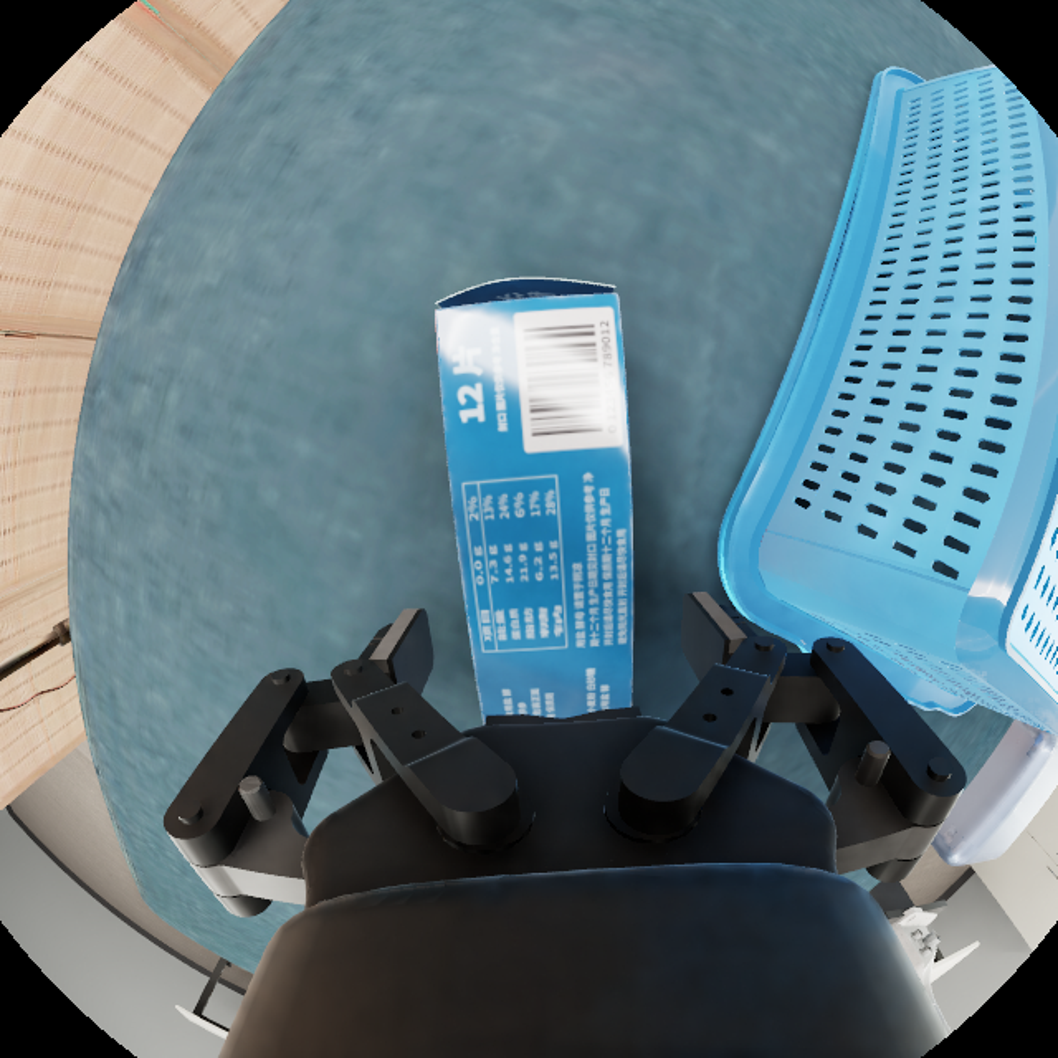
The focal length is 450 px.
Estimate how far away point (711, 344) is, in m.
0.153
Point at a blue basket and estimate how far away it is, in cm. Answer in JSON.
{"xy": [961, 648], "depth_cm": 7.8}
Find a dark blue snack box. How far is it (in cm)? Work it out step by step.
Location: (562, 400)
Endpoints: (451, 505), (631, 490)
Apparent size = √((631 - 451)² + (505 - 490)²) = 181 px
True size ≈ 4.7 cm
Depth = focal length × true size / apparent size = 450 × 4.7 / 181 = 11.7 cm
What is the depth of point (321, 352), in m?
0.157
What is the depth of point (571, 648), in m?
0.127
